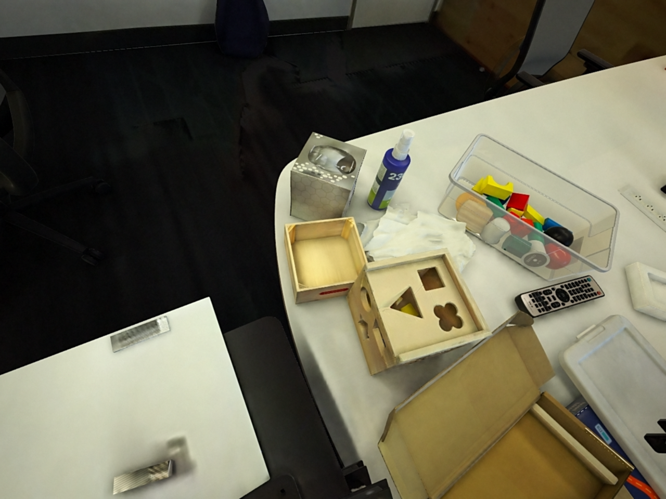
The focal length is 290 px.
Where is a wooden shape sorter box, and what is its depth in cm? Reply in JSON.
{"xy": [434, 336], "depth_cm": 39.1}
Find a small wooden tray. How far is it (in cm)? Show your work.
Position in the image: (332, 255)
Edge pixels: (320, 220), (334, 297)
Size in pixels = √((334 - 320)² + (297 - 220)²) = 78 px
Real size ≈ 14.4 cm
Distance from the camera = focal length · real size / size in pixels = 290 · 14.4 / 78 = 53.5 cm
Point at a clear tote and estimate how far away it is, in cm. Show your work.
Position in the image: (526, 173)
Edge pixels: (509, 257), (556, 173)
Size in pixels = √((556 - 509)² + (257 - 173)²) = 96 px
Real size ≈ 21.1 cm
Distance from the camera = focal length · real size / size in pixels = 290 · 21.1 / 96 = 63.7 cm
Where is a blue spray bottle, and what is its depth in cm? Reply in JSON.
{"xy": [380, 195], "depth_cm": 60.7}
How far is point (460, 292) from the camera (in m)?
0.43
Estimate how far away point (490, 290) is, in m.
0.60
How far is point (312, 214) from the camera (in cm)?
58.1
